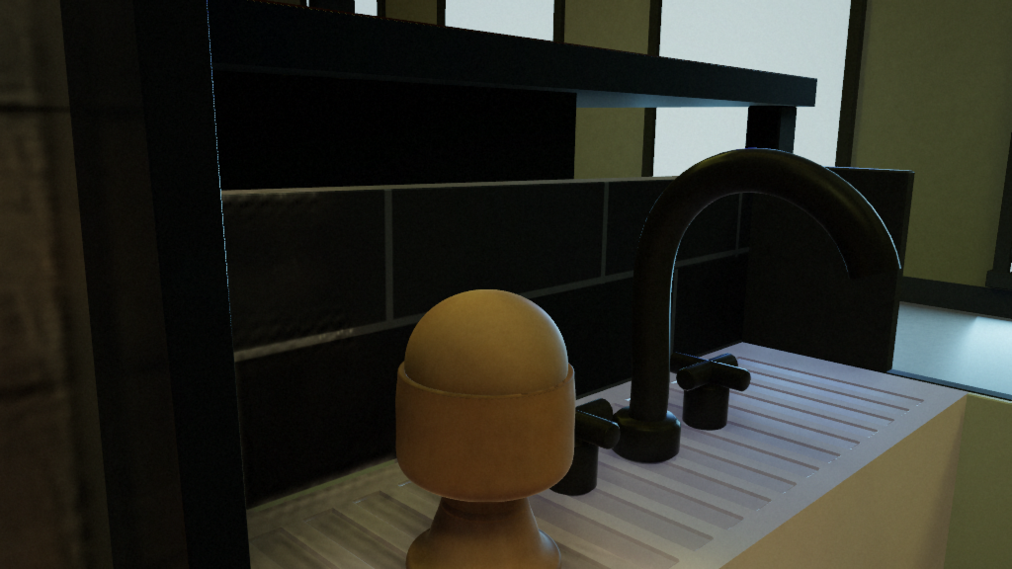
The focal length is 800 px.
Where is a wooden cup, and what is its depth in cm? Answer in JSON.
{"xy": [513, 441], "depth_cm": 18.9}
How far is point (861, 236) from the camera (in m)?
0.225
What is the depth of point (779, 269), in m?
0.432
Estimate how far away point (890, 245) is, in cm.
22.5
